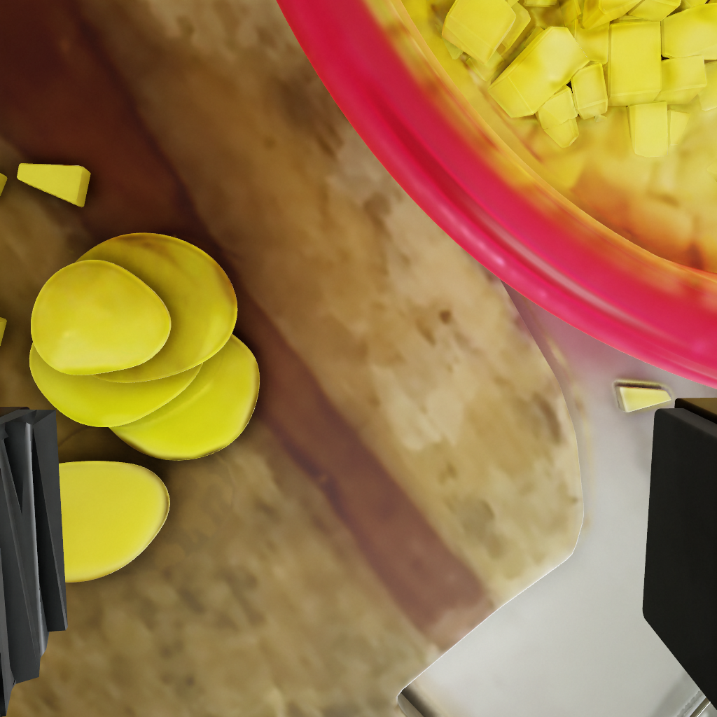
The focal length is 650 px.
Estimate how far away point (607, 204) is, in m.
0.220
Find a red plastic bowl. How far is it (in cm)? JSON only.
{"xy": [472, 197], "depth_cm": 15.8}
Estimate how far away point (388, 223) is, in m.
0.245
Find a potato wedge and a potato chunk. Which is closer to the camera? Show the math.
Potato wedge: at (61, 178), depth: about 21.9 cm
Potato chunk: at (637, 399), depth: about 28.4 cm
Comparison: 21.9 < 28.4
Closer to the camera: potato wedge
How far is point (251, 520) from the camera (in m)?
0.245
